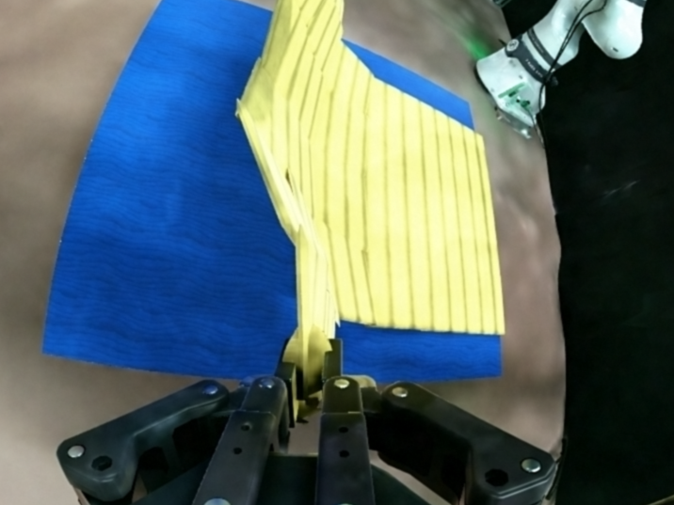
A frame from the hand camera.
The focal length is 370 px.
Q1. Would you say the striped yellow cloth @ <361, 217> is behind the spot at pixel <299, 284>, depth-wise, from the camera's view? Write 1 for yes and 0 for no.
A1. 1

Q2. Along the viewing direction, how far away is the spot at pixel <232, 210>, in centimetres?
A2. 29.3

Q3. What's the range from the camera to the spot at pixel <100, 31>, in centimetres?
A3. 36.2

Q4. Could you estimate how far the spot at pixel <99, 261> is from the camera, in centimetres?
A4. 23.1

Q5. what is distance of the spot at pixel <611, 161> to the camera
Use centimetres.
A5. 64.7

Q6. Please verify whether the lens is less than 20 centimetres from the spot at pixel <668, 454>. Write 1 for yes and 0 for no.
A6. 0

